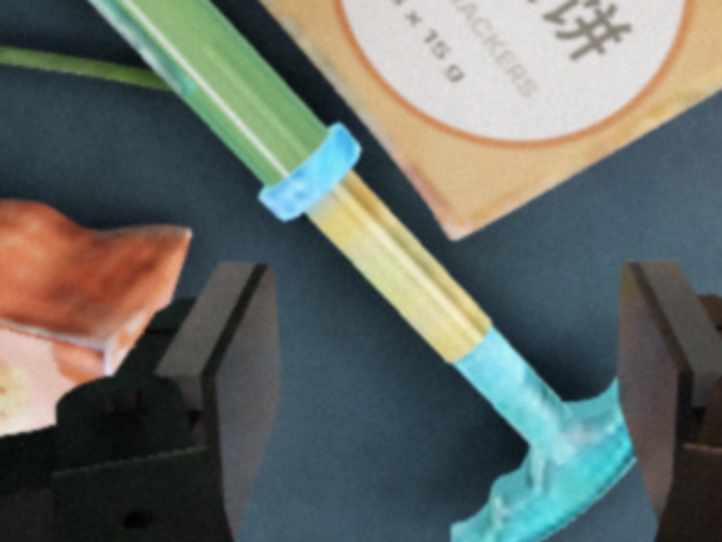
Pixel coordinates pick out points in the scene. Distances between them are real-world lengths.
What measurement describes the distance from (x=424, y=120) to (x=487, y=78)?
0.019m

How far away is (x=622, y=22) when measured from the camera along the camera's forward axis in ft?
0.776

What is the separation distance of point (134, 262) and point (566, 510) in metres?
0.139

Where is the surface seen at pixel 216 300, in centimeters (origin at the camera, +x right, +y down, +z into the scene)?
(-1.8, 0.3, 14.0)

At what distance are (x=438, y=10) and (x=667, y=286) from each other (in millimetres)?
127

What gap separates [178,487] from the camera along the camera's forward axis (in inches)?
3.52

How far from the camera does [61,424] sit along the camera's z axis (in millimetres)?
110

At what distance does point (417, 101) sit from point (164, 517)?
18.9 cm

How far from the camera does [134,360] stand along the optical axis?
0.135m

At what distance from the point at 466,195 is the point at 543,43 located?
0.145 ft

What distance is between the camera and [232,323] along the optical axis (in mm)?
134

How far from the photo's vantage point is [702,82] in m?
0.238

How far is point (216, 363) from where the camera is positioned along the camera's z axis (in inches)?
4.87

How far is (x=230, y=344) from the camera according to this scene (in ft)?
0.421

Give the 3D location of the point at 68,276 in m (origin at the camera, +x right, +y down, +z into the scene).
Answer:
(-0.076, 0.001, 0.304)

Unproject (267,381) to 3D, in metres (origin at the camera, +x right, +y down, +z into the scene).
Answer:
(-0.012, 0.014, 0.152)

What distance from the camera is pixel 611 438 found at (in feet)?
1.033
